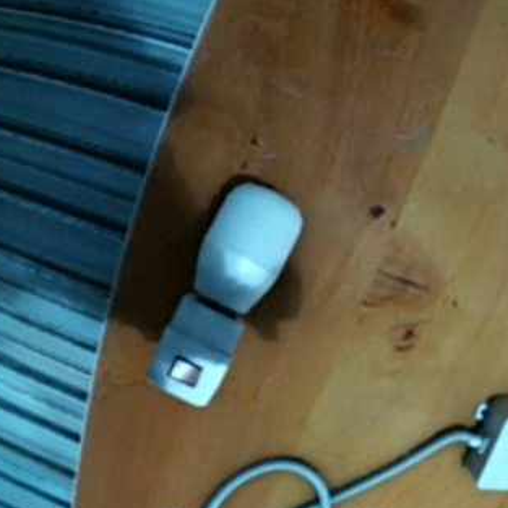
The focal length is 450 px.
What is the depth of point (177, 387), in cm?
23.8
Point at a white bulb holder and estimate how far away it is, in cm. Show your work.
Location: (198, 374)
Opposite edges: (172, 394), (215, 311)
Apparent size = √((215 - 172)² + (394 - 311)²) = 93 px
Physical size ≈ 5.2 cm
Distance from the camera = focal length · physical size / apparent size = 450 · 5.2 / 93 = 25.2 cm
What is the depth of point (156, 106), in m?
0.270
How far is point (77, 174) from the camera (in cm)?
27.0
